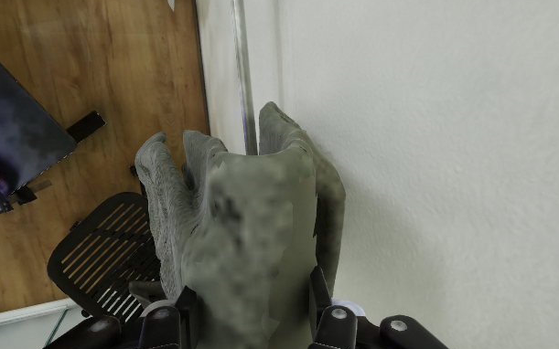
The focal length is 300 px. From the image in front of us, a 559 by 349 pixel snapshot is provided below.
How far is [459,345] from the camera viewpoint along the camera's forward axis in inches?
8.77

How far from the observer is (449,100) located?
0.206m

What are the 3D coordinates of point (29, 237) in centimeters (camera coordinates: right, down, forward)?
(-113.0, 28.8, 132.4)

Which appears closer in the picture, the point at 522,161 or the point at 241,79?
the point at 522,161

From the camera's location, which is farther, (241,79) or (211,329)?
(241,79)

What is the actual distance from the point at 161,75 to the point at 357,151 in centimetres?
134.2

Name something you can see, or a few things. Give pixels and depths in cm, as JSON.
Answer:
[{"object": "black chair", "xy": [138, 260], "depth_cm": 107.1}]

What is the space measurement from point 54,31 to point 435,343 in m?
1.652

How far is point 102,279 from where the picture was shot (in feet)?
3.358

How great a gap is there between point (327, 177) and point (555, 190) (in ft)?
0.384

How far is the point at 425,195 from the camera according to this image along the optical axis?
236 millimetres

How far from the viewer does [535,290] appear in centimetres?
16.9

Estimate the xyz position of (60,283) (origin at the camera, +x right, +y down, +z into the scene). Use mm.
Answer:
(-713, 356, 954)

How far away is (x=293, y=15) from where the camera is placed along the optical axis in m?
0.421

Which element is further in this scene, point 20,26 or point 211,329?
point 20,26

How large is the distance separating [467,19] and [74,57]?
5.045 feet

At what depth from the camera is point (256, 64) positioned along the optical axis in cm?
60.9

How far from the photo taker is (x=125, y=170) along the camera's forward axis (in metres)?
1.417
